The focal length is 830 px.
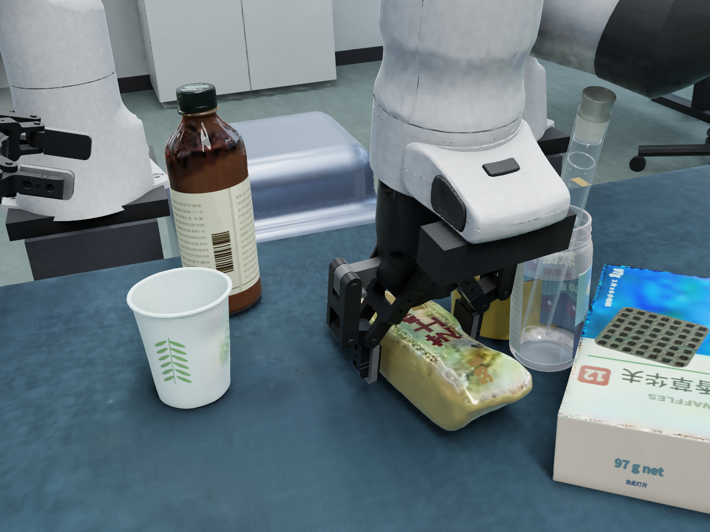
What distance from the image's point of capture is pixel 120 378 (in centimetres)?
63.6

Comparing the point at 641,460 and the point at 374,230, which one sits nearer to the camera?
the point at 641,460

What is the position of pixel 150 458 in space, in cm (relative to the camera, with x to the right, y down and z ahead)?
(-13.6, 12.8, 55.0)

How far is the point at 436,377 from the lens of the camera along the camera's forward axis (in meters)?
0.536

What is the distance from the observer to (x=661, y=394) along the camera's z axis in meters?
0.500

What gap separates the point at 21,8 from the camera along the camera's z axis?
803 millimetres

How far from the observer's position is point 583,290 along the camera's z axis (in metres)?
0.584

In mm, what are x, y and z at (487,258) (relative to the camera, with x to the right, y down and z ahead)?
(74, -4, 462)

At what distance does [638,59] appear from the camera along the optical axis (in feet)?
1.480

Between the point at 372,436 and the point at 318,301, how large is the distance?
195 mm

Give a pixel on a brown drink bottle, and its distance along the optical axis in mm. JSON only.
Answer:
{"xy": [216, 172], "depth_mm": 647}

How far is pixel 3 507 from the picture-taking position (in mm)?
515

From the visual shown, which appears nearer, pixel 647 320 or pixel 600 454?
pixel 600 454

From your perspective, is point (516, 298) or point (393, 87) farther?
point (516, 298)

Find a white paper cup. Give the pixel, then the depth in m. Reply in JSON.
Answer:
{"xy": [195, 371], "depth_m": 0.579}

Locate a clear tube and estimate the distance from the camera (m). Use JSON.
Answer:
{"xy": [584, 153], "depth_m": 0.522}

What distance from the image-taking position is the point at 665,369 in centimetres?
52.3

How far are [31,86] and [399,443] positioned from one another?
1.805 feet

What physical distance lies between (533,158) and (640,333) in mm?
174

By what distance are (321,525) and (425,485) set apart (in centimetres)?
7.1
